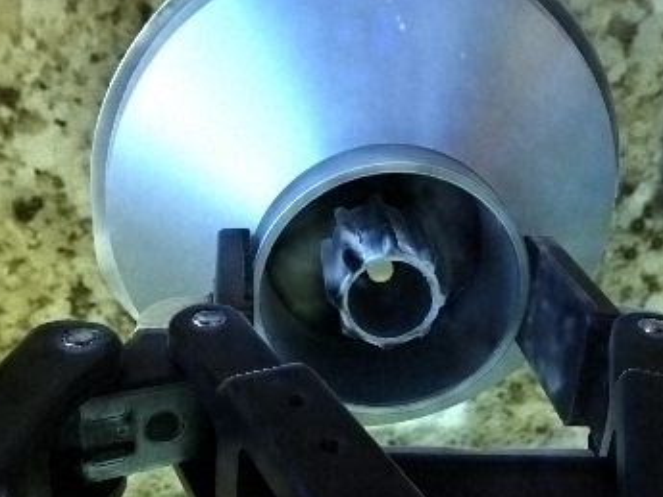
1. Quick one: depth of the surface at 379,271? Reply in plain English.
It's roughly 171 millimeters from the lens.
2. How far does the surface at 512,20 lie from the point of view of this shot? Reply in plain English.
It's roughly 180 millimeters from the lens.
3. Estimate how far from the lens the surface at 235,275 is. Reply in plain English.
Estimated at 140 millimeters.
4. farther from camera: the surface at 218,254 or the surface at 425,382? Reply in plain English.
The surface at 425,382, I'd say.
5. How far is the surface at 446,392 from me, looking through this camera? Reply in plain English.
I'd say 170 millimeters.
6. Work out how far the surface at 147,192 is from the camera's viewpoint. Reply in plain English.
It's about 183 millimeters away.
